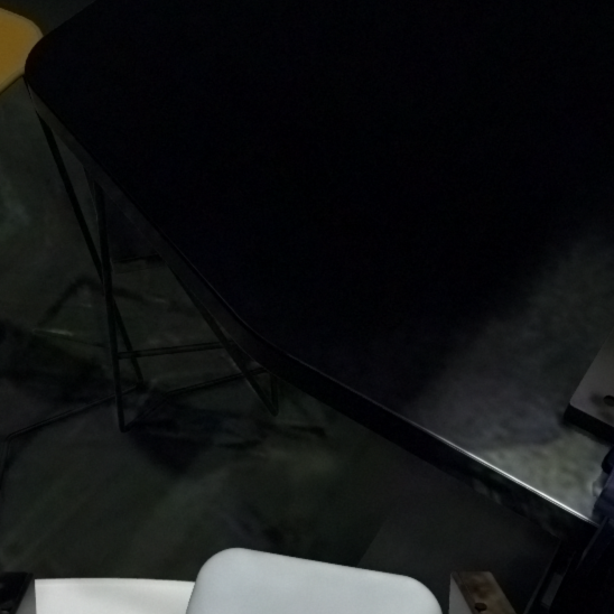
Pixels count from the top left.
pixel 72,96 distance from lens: 593 mm
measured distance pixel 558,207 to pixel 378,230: 107 mm
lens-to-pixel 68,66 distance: 616 mm
